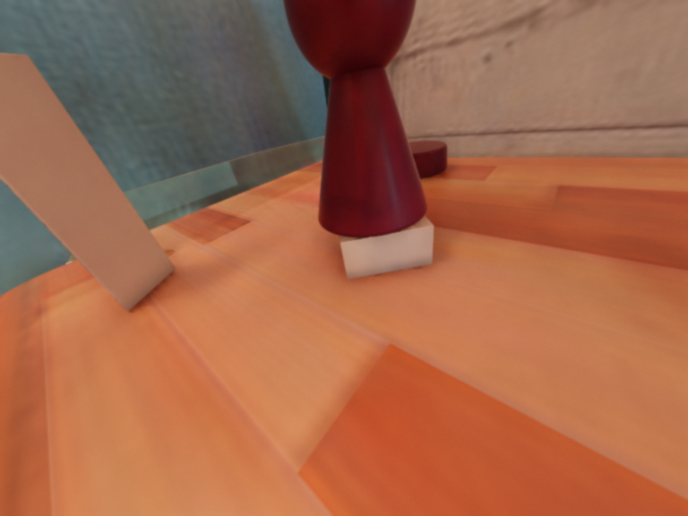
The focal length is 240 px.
What depth does the camera see the point at (283,271) at?
[A] 18.3 centimeters
[B] 73.5 centimeters
[C] 36.7 centimeters
[D] 9.2 centimeters

[D]

I want to know how far the tall beige block near (47,139) is from the camera.
[A] 3.4 centimeters
[B] 6.8 centimeters

[B]

What distance is the point at (560,322) from the camera at?
[A] 5.6 centimeters
[B] 2.6 centimeters

[A]

I want to know how far the dark red pawn near (375,144) is from the camera.
[A] 10.7 centimeters
[B] 6.4 centimeters

[B]

Give me the range from the camera to the point at (391,370).
[A] 2.5 centimeters
[B] 5.3 centimeters

[B]

what is distance of the point at (657,233) to the camera
[A] 30.4 centimeters
[B] 7.6 centimeters
[C] 3.8 centimeters
[D] 15.2 centimeters

[B]

